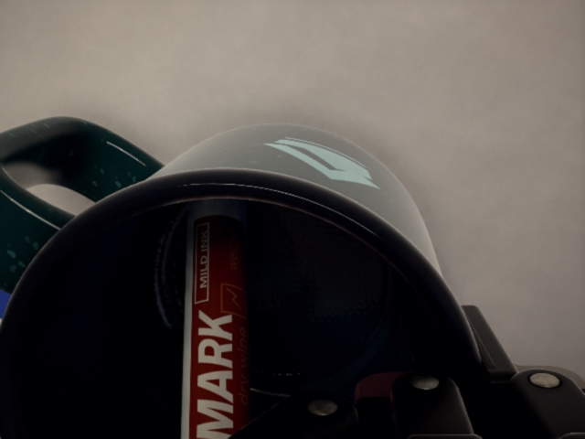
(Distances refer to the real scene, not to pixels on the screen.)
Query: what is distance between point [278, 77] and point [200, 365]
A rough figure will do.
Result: 10 cm
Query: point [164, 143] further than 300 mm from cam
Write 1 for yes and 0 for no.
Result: 0
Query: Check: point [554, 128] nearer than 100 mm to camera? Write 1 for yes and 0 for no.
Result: 0
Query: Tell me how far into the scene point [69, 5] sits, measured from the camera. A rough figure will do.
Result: 22 cm
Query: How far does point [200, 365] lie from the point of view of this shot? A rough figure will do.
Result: 17 cm
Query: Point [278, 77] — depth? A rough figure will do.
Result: 22 cm
